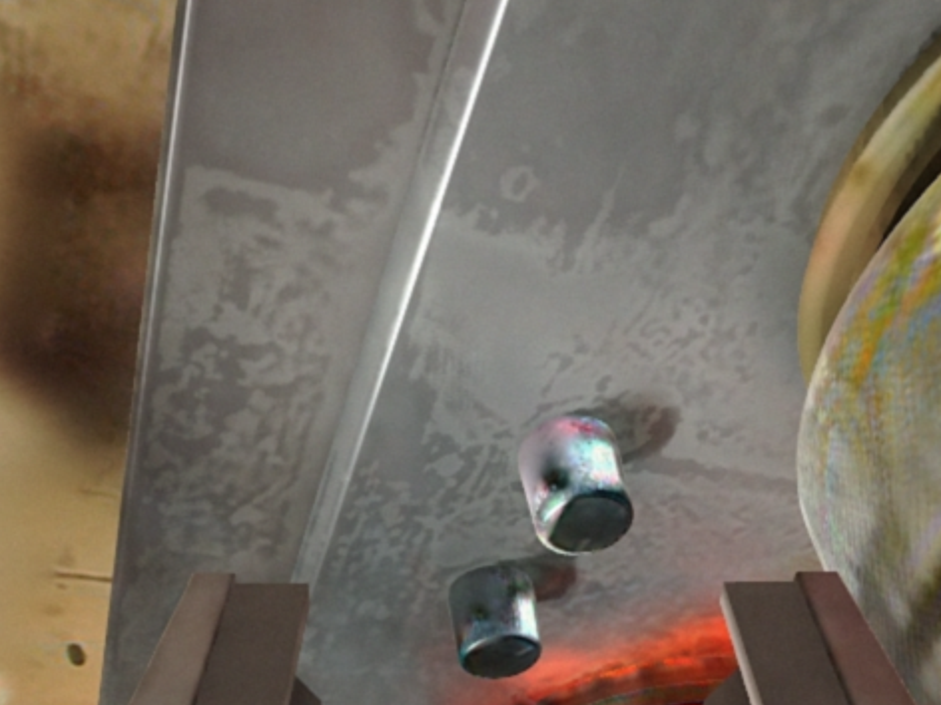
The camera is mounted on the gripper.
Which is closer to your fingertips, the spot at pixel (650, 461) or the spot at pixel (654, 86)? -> the spot at pixel (654, 86)
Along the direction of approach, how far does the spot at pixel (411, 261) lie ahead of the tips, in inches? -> about 9.6 inches
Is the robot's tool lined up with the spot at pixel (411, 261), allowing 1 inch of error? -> nope
